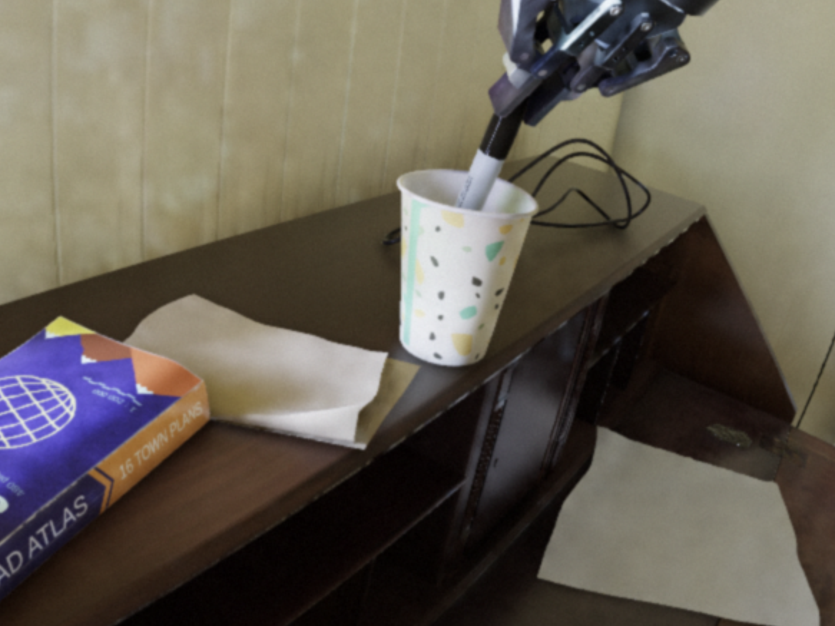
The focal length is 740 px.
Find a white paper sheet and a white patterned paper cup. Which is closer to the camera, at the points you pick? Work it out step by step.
White paper sheet: at (633, 513), depth: about 73.0 cm
White patterned paper cup: at (461, 267), depth: about 43.8 cm
Compare the depths: 43.8 < 73.0
Answer: white patterned paper cup
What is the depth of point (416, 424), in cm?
42.1
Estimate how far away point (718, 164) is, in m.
1.308
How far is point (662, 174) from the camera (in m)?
1.391
